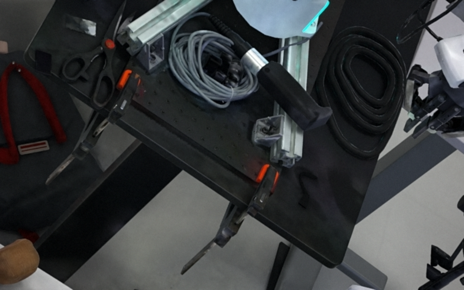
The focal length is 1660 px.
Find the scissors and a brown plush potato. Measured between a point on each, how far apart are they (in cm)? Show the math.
Scissors: pixel (104, 46), depth: about 256.5 cm
Brown plush potato: pixel (19, 252), depth: about 253.7 cm
Offset across the image: about 34.2 cm
Depth offset = 256.5 - 253.7 = 2.8 cm
Straight-line distance = sqrt(offset across the image^2 + depth offset^2) = sqrt(34.2^2 + 2.8^2) = 34.3 cm
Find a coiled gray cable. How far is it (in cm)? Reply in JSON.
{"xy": [207, 38], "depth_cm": 265.5}
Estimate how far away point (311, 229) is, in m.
2.62
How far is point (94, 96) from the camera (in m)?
2.51
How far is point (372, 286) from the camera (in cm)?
358.2
